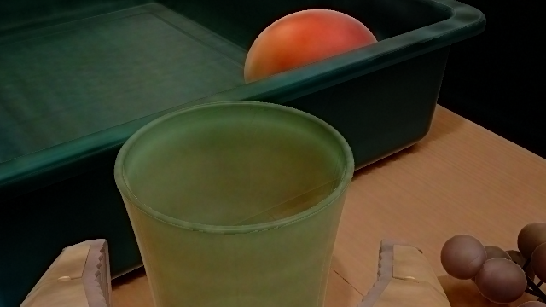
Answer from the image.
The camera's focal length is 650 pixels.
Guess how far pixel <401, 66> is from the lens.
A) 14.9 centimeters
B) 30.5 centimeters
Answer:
B) 30.5 centimeters
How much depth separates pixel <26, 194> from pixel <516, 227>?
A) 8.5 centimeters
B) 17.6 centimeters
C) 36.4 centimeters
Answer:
A) 8.5 centimeters
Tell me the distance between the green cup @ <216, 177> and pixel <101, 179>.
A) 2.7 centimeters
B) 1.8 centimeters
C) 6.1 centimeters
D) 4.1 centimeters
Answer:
D) 4.1 centimeters
